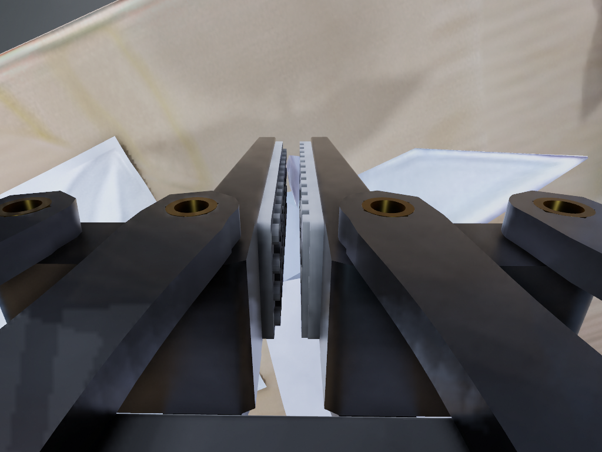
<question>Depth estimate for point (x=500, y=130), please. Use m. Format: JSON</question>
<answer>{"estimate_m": 0.247}</answer>
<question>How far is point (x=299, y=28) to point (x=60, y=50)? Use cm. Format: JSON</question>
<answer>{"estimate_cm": 14.1}</answer>
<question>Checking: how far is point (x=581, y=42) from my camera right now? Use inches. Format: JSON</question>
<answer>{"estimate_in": 9.3}</answer>
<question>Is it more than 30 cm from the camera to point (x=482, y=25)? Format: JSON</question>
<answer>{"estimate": false}</answer>
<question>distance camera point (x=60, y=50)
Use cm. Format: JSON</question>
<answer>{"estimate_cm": 21.4}</answer>
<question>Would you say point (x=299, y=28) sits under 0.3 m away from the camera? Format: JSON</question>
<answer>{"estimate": true}</answer>
